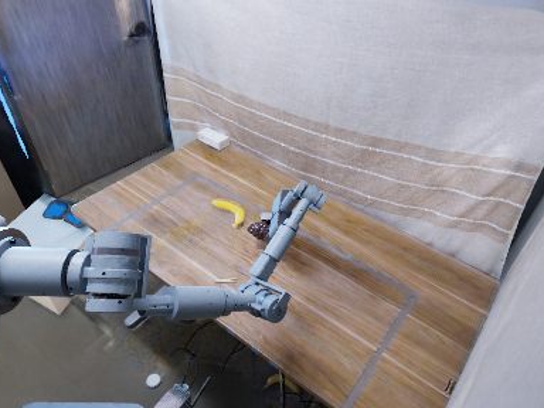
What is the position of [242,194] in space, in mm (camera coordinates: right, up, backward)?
(-120, 39, -1744)

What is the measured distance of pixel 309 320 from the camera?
129.1 cm

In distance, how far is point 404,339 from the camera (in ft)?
4.074

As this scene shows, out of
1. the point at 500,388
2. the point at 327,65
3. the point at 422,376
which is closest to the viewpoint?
the point at 500,388

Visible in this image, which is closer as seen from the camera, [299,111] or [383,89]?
[383,89]

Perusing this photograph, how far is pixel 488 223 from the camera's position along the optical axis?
1356 mm

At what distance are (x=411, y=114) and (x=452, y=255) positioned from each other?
1.893 ft

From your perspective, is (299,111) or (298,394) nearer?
(299,111)

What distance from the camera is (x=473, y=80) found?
3.773 ft

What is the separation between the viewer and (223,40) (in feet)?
5.413

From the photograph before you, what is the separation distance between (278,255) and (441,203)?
68.8 cm

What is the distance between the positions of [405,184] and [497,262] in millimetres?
427

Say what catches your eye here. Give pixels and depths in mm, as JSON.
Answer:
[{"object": "yellow toy banana", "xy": [237, 208], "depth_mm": 1622}]

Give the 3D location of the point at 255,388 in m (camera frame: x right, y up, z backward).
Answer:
(-0.076, -0.898, -2.004)

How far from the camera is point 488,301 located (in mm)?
1348

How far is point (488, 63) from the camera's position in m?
1.102

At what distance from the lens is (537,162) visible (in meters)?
1.150

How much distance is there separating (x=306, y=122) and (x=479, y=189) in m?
0.686
